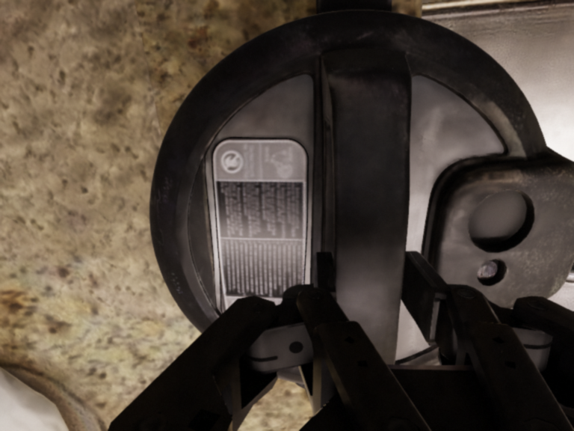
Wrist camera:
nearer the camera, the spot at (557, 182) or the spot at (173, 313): the spot at (557, 182)
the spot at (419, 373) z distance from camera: 9.4 centimetres
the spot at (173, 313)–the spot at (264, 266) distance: 15.6 centimetres
